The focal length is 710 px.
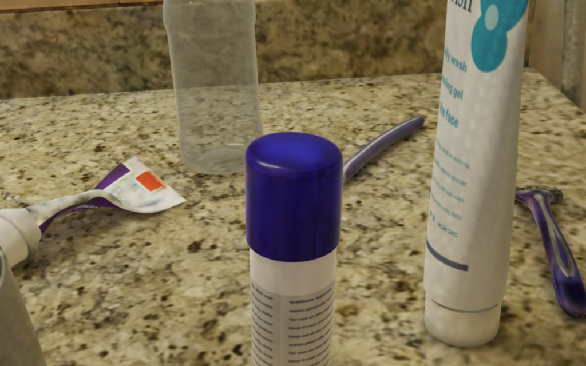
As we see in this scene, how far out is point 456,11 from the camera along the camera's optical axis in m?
0.283

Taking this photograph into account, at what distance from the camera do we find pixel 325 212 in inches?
9.84

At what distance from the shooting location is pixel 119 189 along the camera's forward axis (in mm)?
465

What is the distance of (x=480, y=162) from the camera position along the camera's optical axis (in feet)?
0.932

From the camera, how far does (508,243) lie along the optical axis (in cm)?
30.8

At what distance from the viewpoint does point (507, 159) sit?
0.280m

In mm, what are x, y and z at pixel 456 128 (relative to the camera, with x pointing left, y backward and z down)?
(-67, -291, -22)

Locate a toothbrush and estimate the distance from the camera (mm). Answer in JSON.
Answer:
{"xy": [367, 152], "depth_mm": 499}

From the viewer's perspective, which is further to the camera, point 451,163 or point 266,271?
point 451,163

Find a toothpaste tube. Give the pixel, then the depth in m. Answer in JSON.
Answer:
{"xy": [123, 190], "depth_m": 0.464}

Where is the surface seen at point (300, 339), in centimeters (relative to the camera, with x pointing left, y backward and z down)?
(-0.3, -27.4, 6.0)

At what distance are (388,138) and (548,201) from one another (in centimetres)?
13.5

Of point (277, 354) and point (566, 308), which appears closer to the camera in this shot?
point (277, 354)

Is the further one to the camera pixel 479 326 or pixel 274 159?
pixel 479 326

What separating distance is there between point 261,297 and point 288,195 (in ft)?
0.162

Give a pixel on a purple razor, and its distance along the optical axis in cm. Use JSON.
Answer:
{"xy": [564, 289], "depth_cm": 35.5}

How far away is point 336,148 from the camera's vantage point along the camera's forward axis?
0.255 meters

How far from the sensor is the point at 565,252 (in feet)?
1.227

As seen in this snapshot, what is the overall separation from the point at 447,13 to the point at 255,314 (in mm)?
146
